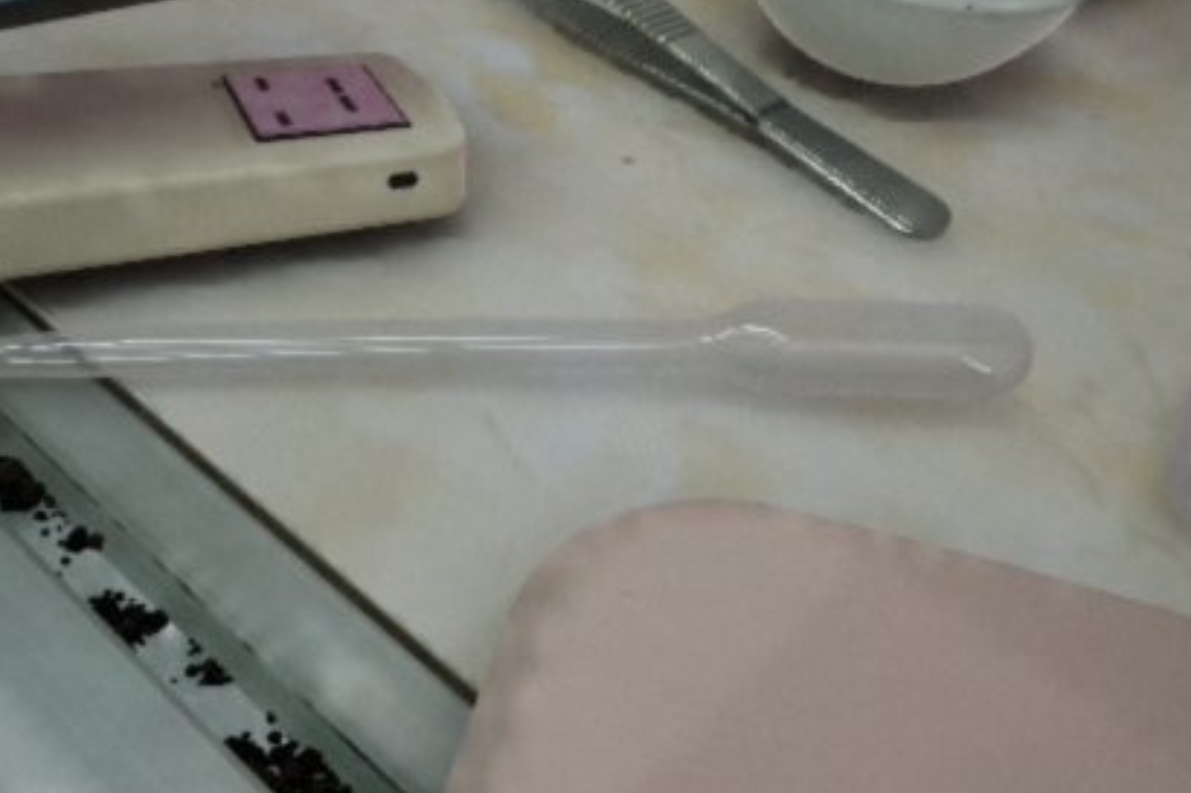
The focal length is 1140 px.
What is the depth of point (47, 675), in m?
0.10
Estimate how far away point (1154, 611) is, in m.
0.08
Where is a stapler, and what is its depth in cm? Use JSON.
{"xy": [364, 143], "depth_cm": 14.8}
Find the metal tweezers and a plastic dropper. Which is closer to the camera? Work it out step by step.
Metal tweezers: at (692, 59), depth ≈ 19.1 cm
Plastic dropper: at (739, 335), depth ≈ 13.5 cm
Comparison: 13.5 < 19.1
Closer: plastic dropper
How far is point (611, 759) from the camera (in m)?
0.07
